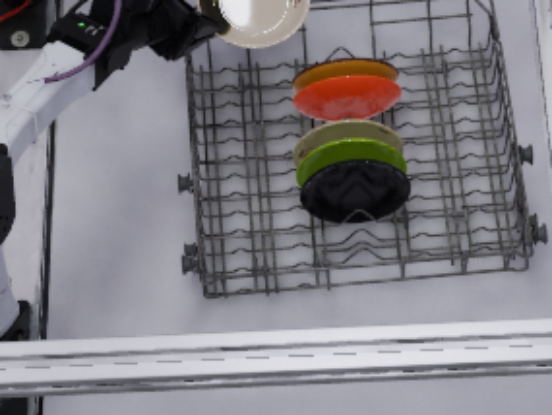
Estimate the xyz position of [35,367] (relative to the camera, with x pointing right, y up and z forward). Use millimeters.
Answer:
(-157, -105, 952)

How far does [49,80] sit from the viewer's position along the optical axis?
164.6cm

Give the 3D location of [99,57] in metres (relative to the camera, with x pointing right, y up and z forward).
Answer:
(-0.206, 0.175, 1.710)

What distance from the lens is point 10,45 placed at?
2.180 metres

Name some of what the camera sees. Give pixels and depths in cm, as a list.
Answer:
- beige plate (262, 16): 196.8 cm
- red orange plate (347, 97): 199.0 cm
- grey wire dish rack (516, 161): 195.9 cm
- black plate (349, 187): 198.8 cm

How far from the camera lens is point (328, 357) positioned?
0.945 metres

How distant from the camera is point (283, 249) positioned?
2.019 meters

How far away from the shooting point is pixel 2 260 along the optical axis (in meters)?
1.742

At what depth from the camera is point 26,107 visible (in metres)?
1.641

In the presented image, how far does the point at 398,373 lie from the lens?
37.74 inches

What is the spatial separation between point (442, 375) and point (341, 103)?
1084mm

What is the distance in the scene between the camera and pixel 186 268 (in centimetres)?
192.1
